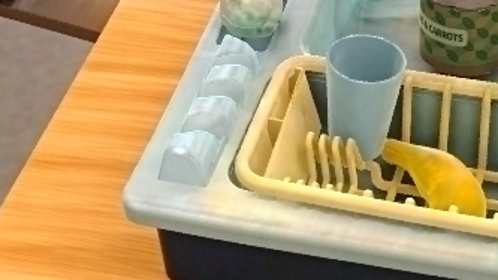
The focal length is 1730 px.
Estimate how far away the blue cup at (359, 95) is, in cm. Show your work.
Physical size ≈ 4.2 cm
Endpoints: (327, 87), (394, 105)
Size in pixels = √((394 − 327)² + (105 − 87)²) = 69 px
Distance = focal length × physical size / size in pixels = 1730 × 4.2 / 69 = 105.3 cm
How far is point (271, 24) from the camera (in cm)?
113.5
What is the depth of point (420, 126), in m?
1.100
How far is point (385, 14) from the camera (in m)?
1.249
